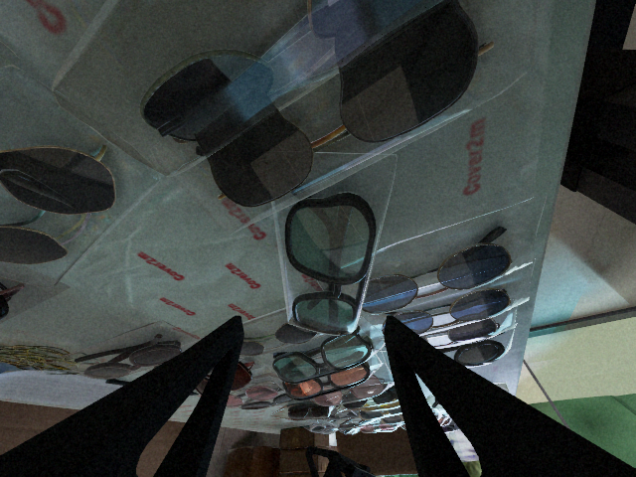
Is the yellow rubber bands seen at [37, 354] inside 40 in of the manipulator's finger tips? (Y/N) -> Y
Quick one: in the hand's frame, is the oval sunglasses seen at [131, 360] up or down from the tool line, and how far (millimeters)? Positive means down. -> 154
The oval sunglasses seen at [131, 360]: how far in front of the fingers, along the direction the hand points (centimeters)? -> 9.9
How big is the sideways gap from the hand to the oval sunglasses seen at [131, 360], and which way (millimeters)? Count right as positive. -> -224
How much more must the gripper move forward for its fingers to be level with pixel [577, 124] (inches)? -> 9.3
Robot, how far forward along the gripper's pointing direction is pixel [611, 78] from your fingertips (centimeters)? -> 22.8
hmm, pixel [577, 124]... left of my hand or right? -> right
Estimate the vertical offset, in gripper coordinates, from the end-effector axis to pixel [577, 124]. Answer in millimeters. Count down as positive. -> -111
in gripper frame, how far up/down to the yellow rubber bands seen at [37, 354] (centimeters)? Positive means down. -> 17.7
